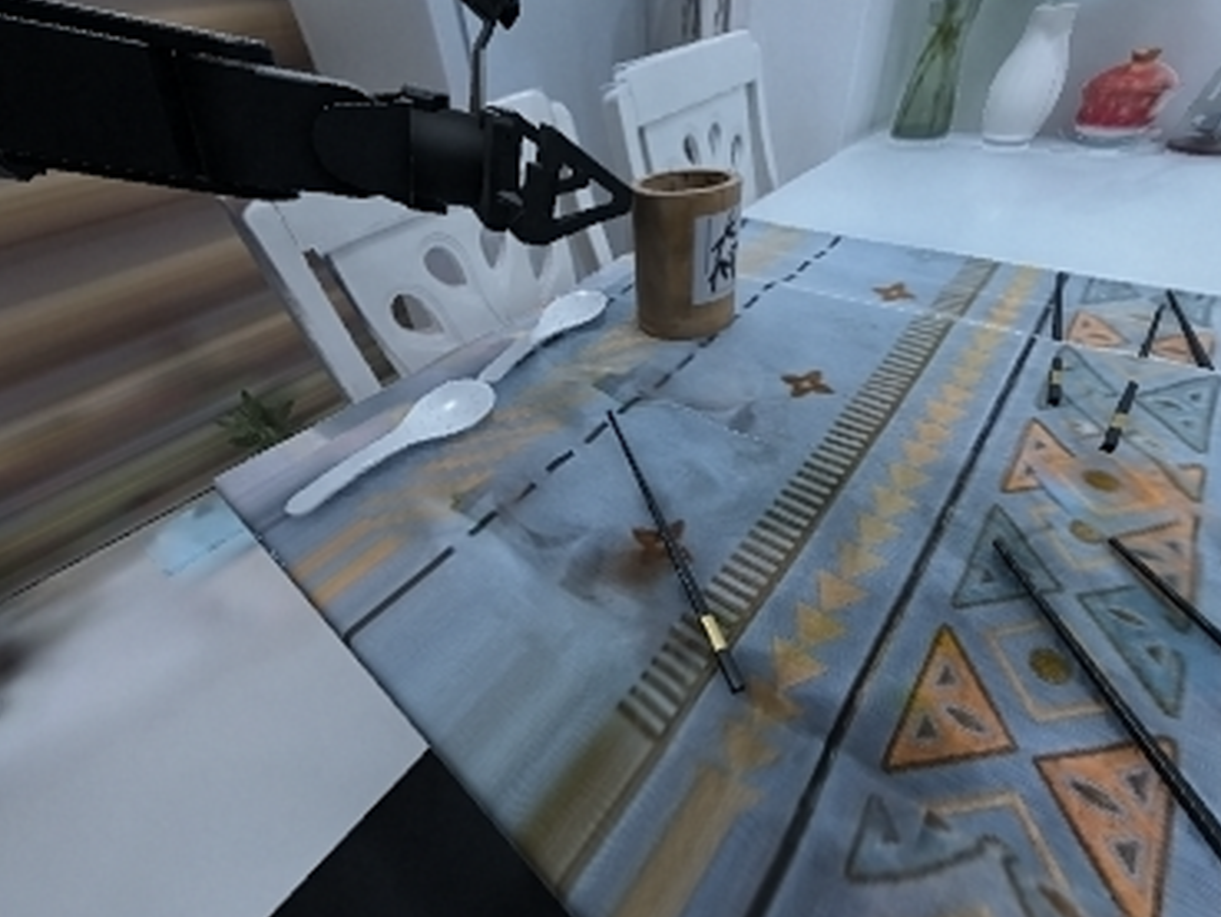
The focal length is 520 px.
Do you know how wide the brown utensil cup at pixel (706, 213) is? 3.4 in
The length of the brown utensil cup at pixel (706, 213) is what? 5.9 in
What is the distance between the camera and the white vase at pixel (1014, 107)? 30.7 in
Which of the two, the brown utensil cup at pixel (706, 213) or the green glass vase at pixel (931, 114), is further from the camera? the green glass vase
